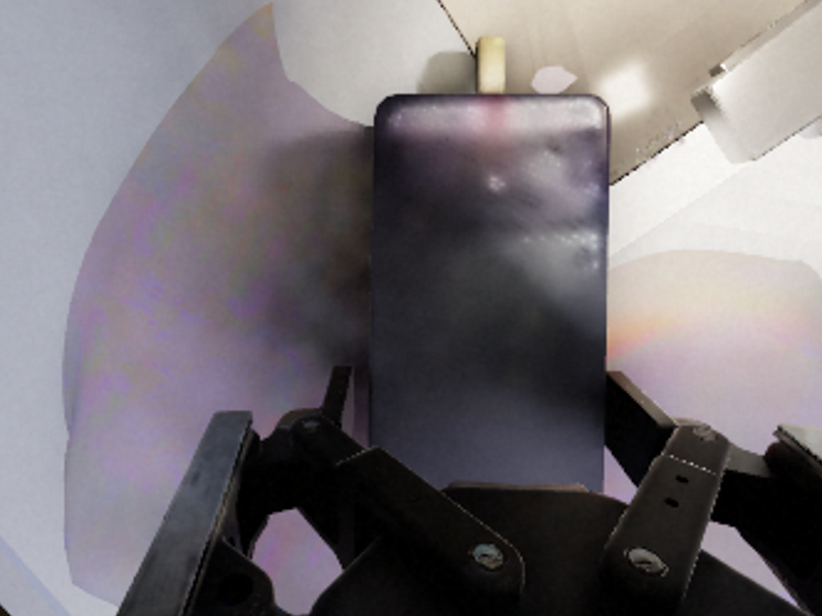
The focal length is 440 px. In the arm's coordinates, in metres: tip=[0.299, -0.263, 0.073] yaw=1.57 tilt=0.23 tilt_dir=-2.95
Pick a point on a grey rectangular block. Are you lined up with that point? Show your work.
Grey rectangular block: at (805, 80)
Going straight down, the gripper lands at: (464, 369)
Offset right in the picture ≈ 0.102 m
Offset up in the picture ≈ 0.101 m
Picture right, in the arm's axes = (cos(yaw), sin(yaw)) = (cos(1.57), sin(1.57)) = (0.001, 1.000)
Picture up, in the arm's axes = (-sin(yaw), cos(yaw)) = (-1.000, 0.001)
Move = offset right × picture right + offset up × picture up = 0.102 × (0.001, 1.000) + 0.101 × (-1.000, 0.001) = (-0.101, 0.102) m
Goal = tip + move = (0.299, -0.263) + (-0.101, 0.102) = (0.198, -0.161) m
Distance to move = √((-0.101)² + 0.102²) = 0.144 m
Lined up (within 0.02 m)? 0.144 ≥ 0.02, so no
